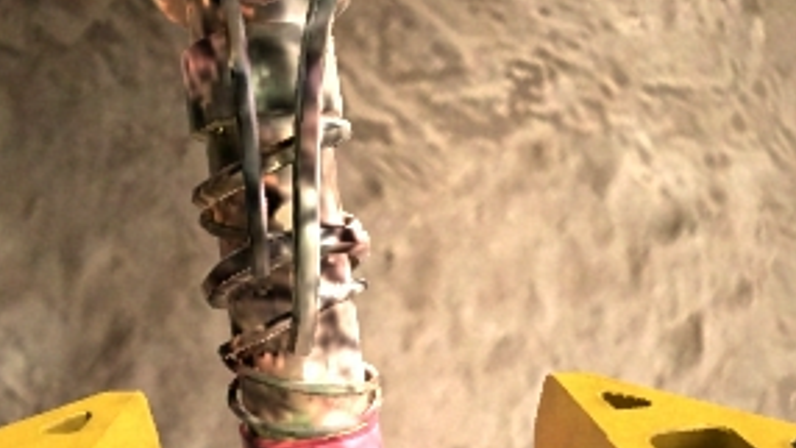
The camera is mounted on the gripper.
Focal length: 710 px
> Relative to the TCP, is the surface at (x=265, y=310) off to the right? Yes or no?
No.
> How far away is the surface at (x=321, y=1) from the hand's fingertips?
Approximately 7.3 centimetres.
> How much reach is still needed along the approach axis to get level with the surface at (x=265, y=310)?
3.8 centimetres from the fingertips.
